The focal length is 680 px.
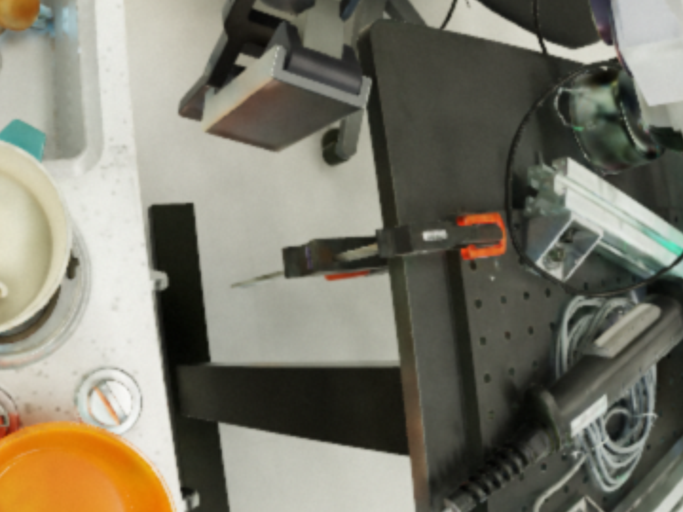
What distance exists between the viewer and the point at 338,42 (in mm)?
197

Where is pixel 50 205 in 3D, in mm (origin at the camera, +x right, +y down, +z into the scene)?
(-194, -36, 426)

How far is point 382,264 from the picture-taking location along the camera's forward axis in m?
0.48

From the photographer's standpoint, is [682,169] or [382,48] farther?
[682,169]

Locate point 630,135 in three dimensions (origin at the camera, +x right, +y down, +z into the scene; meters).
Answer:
(0.237, -0.101, 0.519)

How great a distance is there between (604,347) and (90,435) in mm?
363

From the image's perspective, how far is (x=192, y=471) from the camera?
997 millimetres

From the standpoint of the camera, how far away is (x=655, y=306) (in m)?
0.48

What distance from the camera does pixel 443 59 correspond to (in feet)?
1.57

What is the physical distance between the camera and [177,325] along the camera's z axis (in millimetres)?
1020

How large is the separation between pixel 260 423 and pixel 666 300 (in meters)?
0.48

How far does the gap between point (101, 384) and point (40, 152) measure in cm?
17.1

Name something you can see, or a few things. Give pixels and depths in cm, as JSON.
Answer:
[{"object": "toy", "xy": [10, 2], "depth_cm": 49.9}]

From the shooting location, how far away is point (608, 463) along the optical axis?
491mm

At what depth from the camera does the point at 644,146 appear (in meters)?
0.53

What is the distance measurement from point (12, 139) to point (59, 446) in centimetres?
21.2

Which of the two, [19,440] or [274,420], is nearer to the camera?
[19,440]
